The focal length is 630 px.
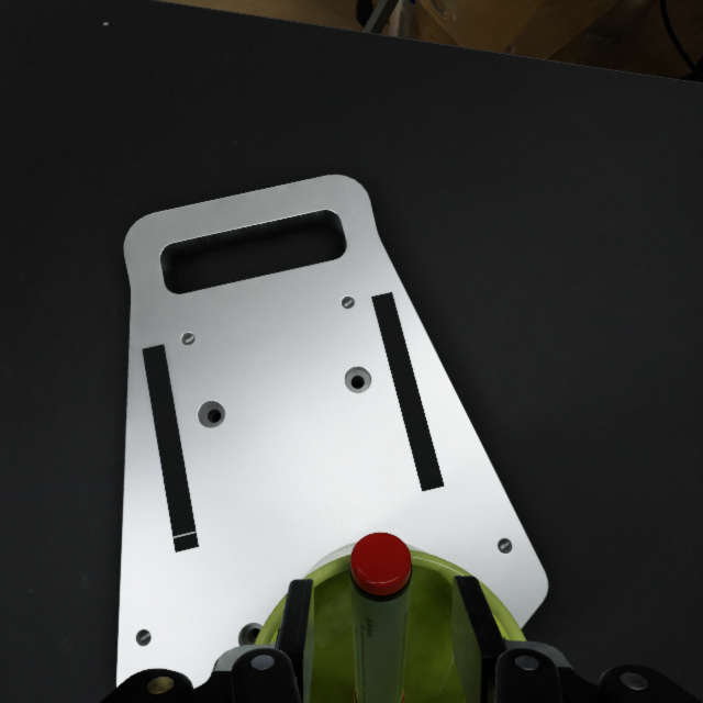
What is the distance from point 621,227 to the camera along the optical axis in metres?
0.338

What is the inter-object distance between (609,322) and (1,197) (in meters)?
0.331

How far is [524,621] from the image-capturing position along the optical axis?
0.894 feet

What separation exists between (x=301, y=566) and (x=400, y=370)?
99mm

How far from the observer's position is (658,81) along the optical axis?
0.360 m

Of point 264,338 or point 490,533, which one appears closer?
point 490,533

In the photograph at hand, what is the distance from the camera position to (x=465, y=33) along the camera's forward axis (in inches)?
37.74

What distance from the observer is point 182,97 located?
1.178 ft

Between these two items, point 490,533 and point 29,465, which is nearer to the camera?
point 490,533

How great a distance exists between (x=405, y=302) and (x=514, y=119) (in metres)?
0.134

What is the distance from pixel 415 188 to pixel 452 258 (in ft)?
0.147

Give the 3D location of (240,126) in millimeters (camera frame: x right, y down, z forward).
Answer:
(-63, -126, 354)

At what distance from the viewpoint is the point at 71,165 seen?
1.144 ft

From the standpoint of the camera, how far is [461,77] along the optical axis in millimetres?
362

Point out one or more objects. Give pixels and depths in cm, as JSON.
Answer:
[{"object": "marker", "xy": [382, 678], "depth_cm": 19.8}]

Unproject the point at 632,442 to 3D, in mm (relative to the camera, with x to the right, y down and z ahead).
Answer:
(138, 45, 310)

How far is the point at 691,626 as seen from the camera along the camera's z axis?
0.950ft

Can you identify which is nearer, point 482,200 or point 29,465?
point 29,465
